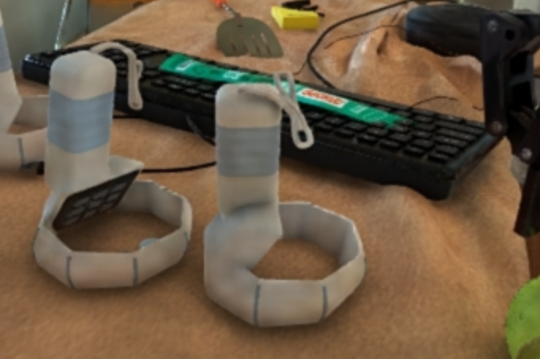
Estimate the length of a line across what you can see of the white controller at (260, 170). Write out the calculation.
Real size ≈ 13.2 cm
Edges: (239, 84), (297, 323)
Size in pixels = √((297 - 239)² + (323 - 84)²) = 246 px
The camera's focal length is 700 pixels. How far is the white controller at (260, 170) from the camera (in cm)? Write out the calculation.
Depth = focal length × real size / size in pixels = 700 × 13.2 / 246 = 37.6 cm
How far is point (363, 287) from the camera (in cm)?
41.2
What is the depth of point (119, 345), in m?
0.359
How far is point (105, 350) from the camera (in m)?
0.356
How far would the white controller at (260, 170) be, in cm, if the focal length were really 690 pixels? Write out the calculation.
Depth = focal length × real size / size in pixels = 690 × 13.2 / 246 = 37.0 cm
